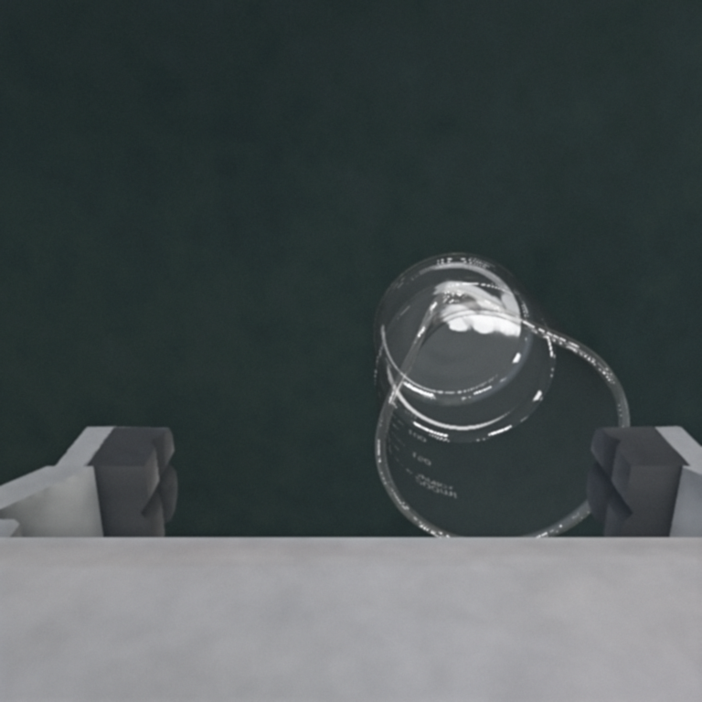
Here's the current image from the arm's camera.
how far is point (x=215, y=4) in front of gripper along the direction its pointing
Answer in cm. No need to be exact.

about 15cm

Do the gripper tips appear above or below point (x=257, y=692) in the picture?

above

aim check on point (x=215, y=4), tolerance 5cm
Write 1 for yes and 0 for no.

0

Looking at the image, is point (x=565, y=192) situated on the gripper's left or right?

right

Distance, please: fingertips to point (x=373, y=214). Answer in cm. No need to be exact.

about 15cm

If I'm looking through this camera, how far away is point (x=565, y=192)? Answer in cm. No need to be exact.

about 26cm

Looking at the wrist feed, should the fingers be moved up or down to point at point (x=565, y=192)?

up

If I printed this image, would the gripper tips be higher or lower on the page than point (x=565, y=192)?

lower

